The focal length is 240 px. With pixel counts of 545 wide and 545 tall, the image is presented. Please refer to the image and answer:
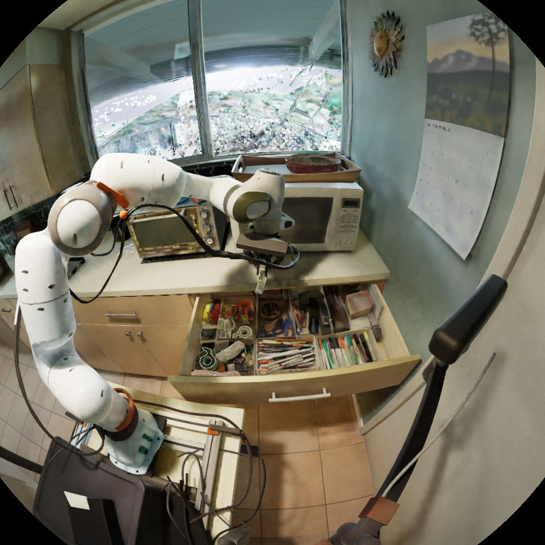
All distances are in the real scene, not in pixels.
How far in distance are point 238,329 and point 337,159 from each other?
868 mm

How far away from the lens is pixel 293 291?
1.040 m

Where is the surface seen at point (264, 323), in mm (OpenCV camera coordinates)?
(-33, 215, 980)

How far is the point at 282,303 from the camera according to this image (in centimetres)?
106.6

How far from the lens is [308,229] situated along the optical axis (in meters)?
0.912

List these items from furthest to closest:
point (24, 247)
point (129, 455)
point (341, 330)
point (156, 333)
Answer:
1. point (156, 333)
2. point (341, 330)
3. point (129, 455)
4. point (24, 247)

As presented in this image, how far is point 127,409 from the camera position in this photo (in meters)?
0.448

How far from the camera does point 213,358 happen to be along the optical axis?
0.762m

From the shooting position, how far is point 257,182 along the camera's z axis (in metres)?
0.551

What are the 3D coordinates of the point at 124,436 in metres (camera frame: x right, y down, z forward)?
(-0.383, 0.425, 0.418)

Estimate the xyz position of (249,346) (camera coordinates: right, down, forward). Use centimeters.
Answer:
(-9.0, 29.0, 88.3)

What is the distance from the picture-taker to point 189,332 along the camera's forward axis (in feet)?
2.592

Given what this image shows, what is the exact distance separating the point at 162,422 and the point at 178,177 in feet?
2.206

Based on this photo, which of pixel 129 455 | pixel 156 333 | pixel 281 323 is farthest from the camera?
pixel 156 333

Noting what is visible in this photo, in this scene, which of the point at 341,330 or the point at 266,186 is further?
the point at 341,330

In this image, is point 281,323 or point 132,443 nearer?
point 132,443

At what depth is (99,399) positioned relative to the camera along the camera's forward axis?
0.292 m

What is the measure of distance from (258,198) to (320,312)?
0.578 meters

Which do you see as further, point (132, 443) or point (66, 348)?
point (132, 443)

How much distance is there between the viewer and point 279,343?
86.1cm

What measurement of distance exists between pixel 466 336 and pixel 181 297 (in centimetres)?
94.1

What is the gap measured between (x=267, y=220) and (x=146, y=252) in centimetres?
69.1

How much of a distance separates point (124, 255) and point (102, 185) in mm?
971
